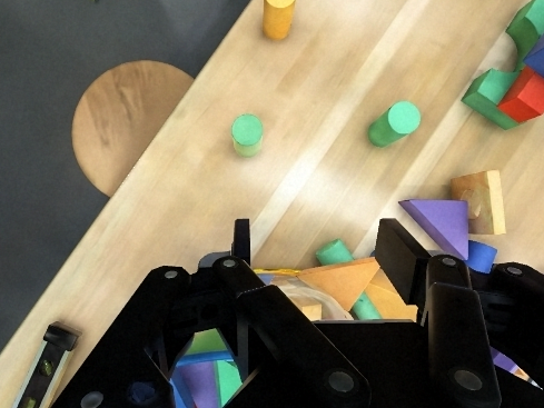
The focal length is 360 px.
The orange block located at (483, 179) lies at roughly 436 mm from the camera.
The range from the camera to the black spirit level located at (39, 388) is 438 mm.
Measured from the camera, the green arch block located at (526, 19) is 486 mm away.
From the purple block located at (449, 218) to the orange cylinder located at (277, 6) it is 330 mm.
The segment joining the spot at pixel (432, 82) and the black spirit level located at (39, 388) has a length of 658 mm.
As for the spot at pixel (186, 378) and the green cylindrical block located at (338, 249), the farther away is the green cylindrical block located at (338, 249).
The camera is separated from the spot at pixel (432, 82) by 510 mm.
